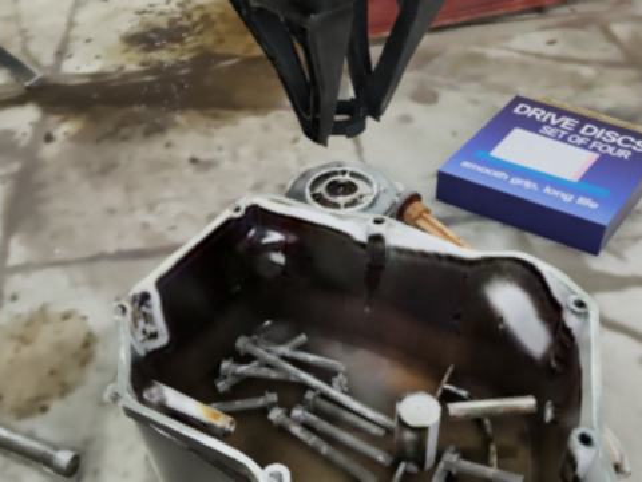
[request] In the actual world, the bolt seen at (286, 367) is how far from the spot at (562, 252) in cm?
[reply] 22.3 cm.
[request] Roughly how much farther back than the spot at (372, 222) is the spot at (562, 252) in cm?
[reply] 12.2 cm.
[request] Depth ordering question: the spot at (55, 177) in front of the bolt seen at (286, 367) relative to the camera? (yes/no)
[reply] No.
